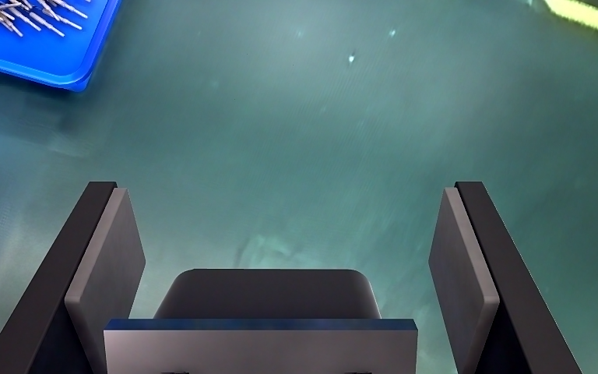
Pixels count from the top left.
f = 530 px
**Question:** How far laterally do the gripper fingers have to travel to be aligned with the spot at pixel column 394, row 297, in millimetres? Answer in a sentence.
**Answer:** With respect to the gripper tips, the lateral displacement of the spot at pixel column 394, row 297 is 95 mm right.

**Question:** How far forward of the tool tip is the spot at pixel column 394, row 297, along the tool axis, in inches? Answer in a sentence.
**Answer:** Moving straight along its axis, the tool tip reaches the level of the spot at pixel column 394, row 297 after 9.2 in.

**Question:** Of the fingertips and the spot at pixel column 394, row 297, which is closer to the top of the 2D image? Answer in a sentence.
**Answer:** The fingertips are nearer the top of the 2D image than the spot at pixel column 394, row 297.

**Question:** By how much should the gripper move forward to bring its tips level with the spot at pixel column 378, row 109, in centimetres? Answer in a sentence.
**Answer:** The approach-axis offset between the TCP and the spot at pixel column 378, row 109 is 38.8 cm.

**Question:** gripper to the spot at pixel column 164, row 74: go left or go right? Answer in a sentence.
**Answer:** Relative to the end effector, the spot at pixel column 164, row 74 falls on the left.

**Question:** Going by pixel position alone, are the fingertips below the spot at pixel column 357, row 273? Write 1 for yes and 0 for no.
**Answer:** 0.

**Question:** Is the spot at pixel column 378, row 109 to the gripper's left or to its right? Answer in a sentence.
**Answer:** The spot at pixel column 378, row 109 is positioned to the gripper's right.

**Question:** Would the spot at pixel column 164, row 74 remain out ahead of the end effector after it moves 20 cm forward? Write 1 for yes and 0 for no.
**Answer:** 1

